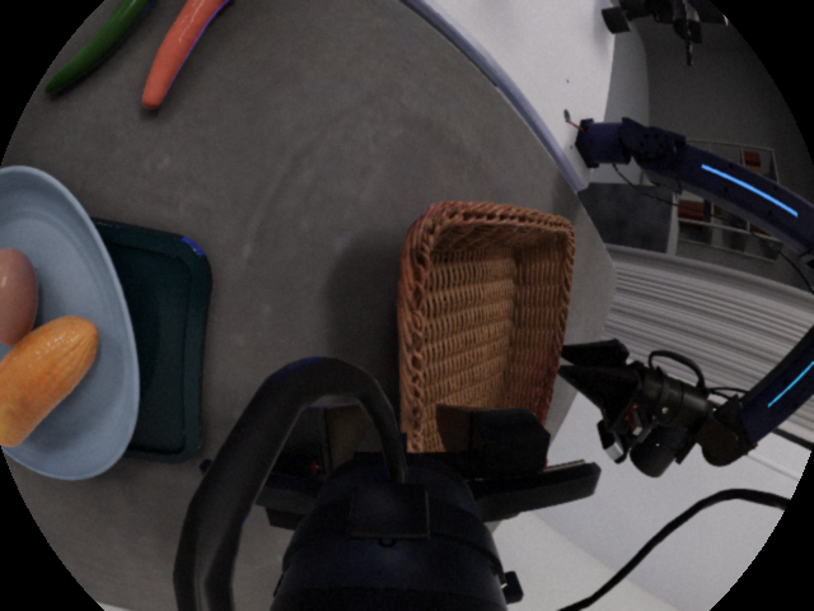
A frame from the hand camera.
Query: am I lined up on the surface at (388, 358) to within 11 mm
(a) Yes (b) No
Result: b
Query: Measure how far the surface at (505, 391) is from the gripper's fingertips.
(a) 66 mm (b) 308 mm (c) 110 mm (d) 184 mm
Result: d
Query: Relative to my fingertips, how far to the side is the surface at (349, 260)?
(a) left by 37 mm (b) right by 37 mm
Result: a
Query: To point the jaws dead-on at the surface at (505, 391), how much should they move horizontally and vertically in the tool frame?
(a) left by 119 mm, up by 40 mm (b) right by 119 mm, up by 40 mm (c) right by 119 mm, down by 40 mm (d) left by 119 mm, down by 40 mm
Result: c
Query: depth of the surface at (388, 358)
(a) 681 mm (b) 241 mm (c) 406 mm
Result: b
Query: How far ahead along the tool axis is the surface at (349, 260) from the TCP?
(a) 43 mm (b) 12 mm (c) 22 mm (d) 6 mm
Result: c
